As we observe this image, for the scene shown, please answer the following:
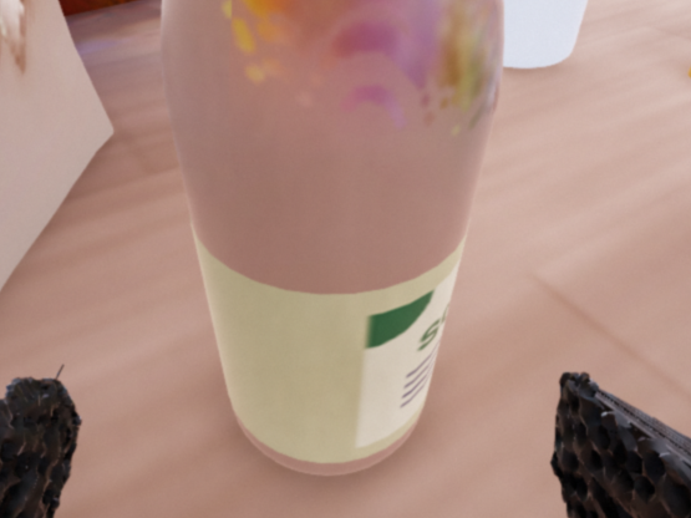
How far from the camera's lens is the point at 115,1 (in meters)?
0.443

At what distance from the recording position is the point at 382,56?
0.069 m

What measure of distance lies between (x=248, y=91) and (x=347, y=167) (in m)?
0.018

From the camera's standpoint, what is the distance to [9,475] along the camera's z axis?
0.078 meters

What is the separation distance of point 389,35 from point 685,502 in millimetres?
70

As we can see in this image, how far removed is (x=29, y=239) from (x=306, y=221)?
0.184 meters

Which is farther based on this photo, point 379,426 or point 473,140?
point 379,426

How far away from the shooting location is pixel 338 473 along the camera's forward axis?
0.148m

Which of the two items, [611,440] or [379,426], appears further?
[379,426]

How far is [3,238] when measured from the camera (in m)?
0.200

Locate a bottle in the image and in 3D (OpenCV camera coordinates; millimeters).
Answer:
(377, 115), at (5, -20, 73)

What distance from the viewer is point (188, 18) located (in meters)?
0.074

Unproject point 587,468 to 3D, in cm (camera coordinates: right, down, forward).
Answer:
(3.9, 3.4, 8.7)

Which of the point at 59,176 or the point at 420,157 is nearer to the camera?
the point at 420,157

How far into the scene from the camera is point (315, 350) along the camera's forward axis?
107mm

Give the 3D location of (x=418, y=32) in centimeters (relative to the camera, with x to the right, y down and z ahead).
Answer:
(1.0, -3.0, 7.0)

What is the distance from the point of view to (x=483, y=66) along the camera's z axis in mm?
80

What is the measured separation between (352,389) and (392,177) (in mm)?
57
